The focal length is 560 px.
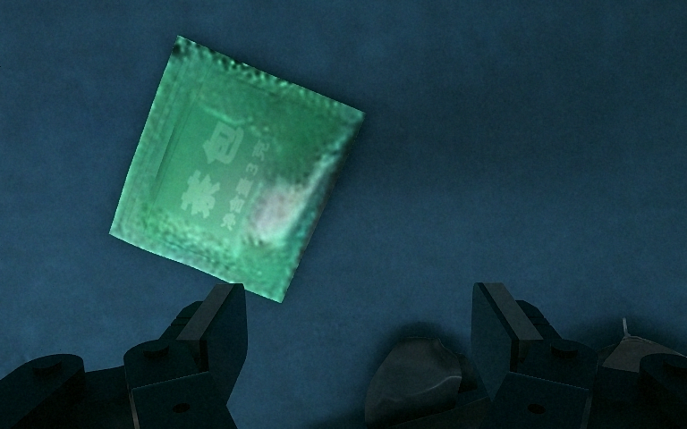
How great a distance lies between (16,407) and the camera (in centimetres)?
9.1

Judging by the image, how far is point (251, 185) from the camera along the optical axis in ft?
0.80

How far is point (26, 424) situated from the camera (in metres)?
0.09

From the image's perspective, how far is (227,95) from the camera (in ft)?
0.79

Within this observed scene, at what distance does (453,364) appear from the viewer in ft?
0.81

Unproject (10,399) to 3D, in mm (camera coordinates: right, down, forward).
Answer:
(-55, 31, 93)

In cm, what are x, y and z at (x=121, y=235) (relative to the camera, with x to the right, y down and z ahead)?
(-10.3, 1.0, 26.0)

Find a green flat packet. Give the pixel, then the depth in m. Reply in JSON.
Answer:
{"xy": [258, 204], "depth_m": 0.245}

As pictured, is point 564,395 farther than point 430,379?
No

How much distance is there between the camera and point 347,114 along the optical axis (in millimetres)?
242

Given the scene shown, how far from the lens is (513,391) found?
0.277ft

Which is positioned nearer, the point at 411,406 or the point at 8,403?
the point at 8,403

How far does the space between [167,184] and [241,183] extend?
0.04 metres

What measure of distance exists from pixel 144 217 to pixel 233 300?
0.444 ft

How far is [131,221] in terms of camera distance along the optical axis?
0.26m

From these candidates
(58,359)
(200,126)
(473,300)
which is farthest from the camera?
(200,126)

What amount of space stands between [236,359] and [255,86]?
0.446 ft

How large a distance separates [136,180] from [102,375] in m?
0.16
